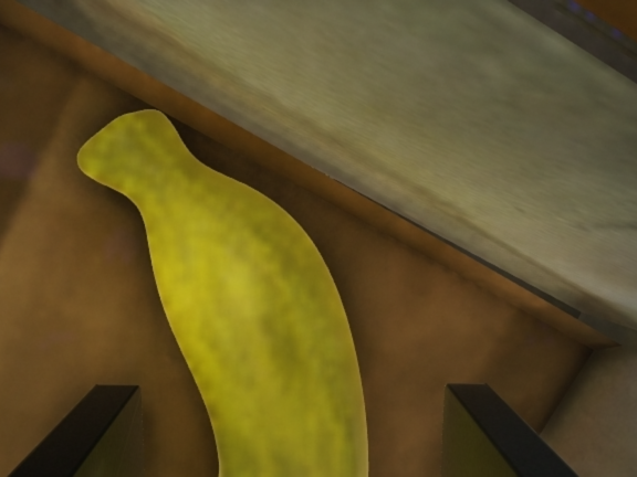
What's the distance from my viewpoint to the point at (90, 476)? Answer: 6.1cm
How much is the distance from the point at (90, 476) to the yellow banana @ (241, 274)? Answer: 3.1cm
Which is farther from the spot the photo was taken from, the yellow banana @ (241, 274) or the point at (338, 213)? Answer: The point at (338, 213)
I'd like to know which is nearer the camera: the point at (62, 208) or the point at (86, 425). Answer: The point at (86, 425)
